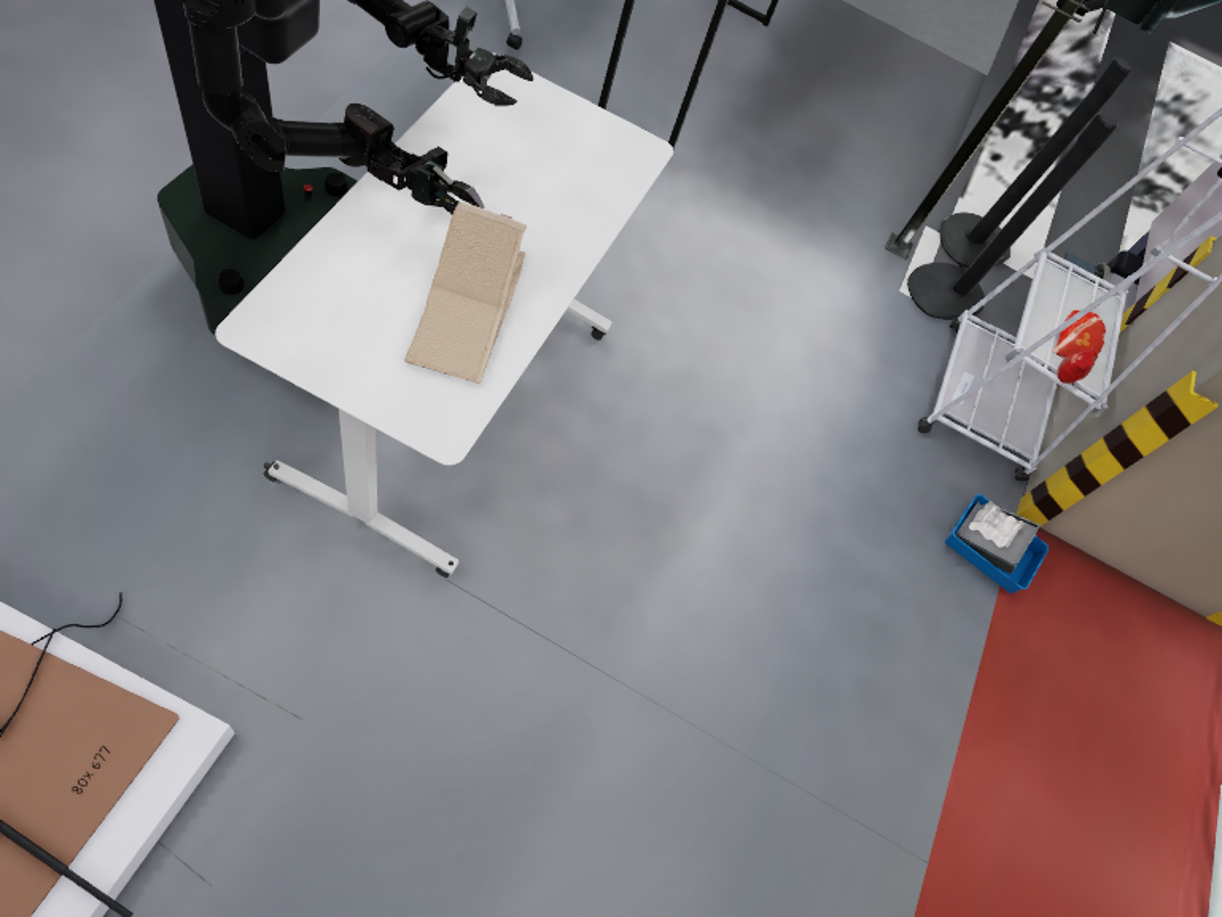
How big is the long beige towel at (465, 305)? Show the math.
True size: about 37.8 cm
Opposite edges: (444, 372), (496, 213)
Size in pixels = sqrt((496 - 444)^2 + (372 - 213)^2) = 167 px
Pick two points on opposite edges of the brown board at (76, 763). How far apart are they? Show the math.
True size: about 30.8 cm
Opposite edges: (8, 726), (125, 791)
Size in pixels = sqrt((125 - 8)^2 + (791 - 726)^2) = 134 px
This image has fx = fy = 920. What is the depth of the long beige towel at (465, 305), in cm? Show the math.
Depth = focal length * true size / size in pixels = 920 * 37.8 / 167 = 208.2 cm
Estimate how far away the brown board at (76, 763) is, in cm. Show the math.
Depth = focal length * true size / size in pixels = 920 * 30.8 / 134 = 211.5 cm
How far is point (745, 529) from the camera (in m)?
2.911
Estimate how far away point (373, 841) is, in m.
2.253
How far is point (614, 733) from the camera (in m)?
2.511
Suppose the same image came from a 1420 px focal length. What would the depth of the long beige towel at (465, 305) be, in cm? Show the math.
Depth = focal length * true size / size in pixels = 1420 * 37.8 / 167 = 321.4 cm
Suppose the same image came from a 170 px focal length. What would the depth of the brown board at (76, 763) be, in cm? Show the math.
Depth = focal length * true size / size in pixels = 170 * 30.8 / 134 = 39.1 cm
